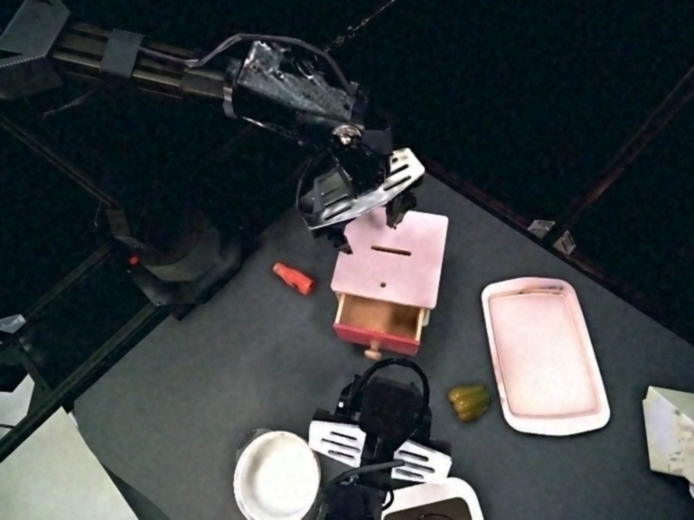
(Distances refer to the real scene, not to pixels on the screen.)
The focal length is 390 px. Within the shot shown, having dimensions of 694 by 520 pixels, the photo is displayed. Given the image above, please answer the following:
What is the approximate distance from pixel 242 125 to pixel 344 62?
253mm

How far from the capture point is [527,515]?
1.694 ft

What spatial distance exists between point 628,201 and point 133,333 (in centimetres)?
78.0

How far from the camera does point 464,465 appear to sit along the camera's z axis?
0.546 meters

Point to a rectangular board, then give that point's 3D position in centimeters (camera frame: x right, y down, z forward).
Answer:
(546, 375), at (29.9, 17.3, 57.9)

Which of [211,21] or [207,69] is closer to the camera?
[207,69]

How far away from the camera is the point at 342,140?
329 mm

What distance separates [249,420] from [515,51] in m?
0.624

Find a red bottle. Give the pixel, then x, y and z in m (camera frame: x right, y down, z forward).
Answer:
(288,273), at (-0.099, 0.022, 0.656)

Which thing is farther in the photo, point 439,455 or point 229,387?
point 229,387

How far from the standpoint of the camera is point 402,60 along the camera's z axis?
60.4 cm

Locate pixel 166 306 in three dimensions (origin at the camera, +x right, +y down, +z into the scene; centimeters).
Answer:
(-30.8, 8.0, 66.0)

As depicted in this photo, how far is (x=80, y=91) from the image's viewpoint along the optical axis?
1.929 ft

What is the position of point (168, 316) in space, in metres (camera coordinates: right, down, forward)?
(-0.313, 0.099, 0.676)

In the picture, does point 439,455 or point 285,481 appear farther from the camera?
point 285,481

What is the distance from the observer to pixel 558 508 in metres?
0.516

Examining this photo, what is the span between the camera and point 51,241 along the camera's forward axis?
2.173 ft

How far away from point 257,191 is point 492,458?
1.981 feet

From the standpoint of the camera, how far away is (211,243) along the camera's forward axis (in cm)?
65.5
